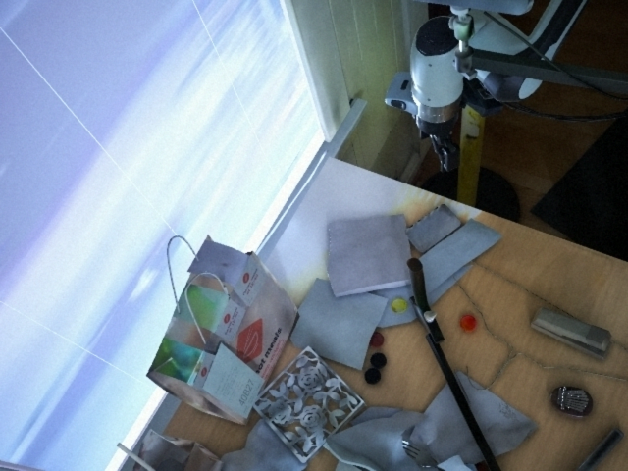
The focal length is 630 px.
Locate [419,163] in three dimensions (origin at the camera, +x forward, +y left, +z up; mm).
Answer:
(2250, -377, 258)

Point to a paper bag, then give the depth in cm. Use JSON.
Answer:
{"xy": [219, 373], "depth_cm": 104.6}

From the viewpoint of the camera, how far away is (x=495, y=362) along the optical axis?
1.18 meters

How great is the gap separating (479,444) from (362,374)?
252 mm

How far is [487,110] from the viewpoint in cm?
109.1

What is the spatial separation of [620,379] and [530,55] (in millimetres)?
597

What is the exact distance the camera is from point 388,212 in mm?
1368

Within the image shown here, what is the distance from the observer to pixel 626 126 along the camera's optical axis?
2185mm

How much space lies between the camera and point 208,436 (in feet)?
4.01

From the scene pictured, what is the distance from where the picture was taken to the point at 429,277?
1.28 metres

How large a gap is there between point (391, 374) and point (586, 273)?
428 mm

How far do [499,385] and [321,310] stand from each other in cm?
36.9

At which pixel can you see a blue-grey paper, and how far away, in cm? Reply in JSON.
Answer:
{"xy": [460, 254], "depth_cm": 128.1}

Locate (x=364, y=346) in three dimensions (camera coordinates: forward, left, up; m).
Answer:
(1.228, -0.099, -0.218)

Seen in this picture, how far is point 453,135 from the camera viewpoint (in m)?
2.31

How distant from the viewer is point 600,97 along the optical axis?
7.418 feet

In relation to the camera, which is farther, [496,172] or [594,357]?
[496,172]

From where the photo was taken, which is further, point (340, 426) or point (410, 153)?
point (410, 153)

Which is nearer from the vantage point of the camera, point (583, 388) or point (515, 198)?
point (583, 388)
